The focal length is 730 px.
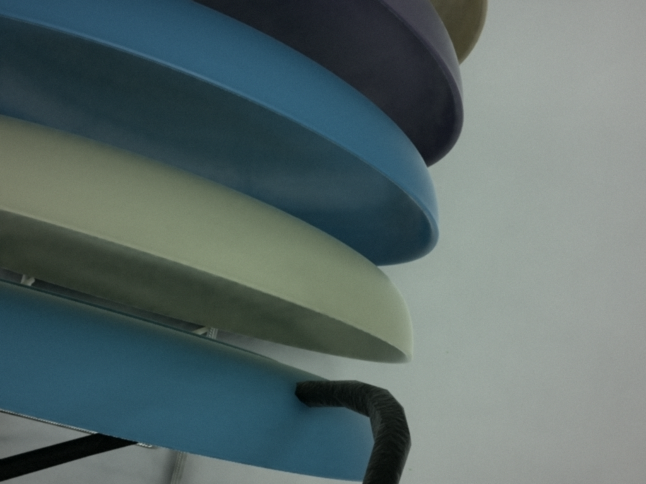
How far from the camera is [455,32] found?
257 millimetres

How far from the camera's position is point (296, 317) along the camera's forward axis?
303mm

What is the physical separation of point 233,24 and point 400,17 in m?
0.041

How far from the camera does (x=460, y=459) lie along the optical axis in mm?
354

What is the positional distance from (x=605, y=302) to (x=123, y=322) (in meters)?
0.287

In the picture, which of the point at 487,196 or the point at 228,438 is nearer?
the point at 228,438

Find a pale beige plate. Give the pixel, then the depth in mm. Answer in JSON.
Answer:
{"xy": [76, 241], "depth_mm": 308}

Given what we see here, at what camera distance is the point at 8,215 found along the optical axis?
28.8 cm

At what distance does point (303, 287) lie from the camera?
158 mm

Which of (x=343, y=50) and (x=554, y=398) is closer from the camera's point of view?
(x=343, y=50)

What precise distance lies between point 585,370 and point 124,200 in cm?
29.2

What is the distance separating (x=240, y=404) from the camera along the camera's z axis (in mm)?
154

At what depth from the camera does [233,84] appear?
0.483 feet

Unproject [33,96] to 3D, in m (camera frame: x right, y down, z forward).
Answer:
(-0.099, -0.050, 0.251)

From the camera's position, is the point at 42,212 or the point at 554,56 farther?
the point at 554,56

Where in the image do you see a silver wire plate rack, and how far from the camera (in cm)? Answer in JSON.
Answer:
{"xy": [178, 475], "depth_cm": 32.4}

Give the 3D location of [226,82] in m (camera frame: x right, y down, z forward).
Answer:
(-0.019, -0.032, 0.146)

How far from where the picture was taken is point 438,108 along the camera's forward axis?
0.804 feet

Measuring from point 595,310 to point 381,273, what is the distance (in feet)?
0.718
